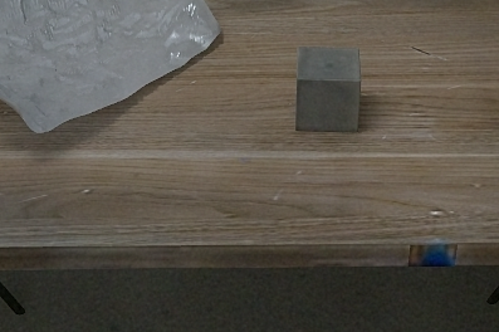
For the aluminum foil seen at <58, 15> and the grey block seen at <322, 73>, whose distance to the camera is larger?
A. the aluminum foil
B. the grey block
A. the aluminum foil
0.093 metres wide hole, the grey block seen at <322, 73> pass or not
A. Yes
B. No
A. Yes
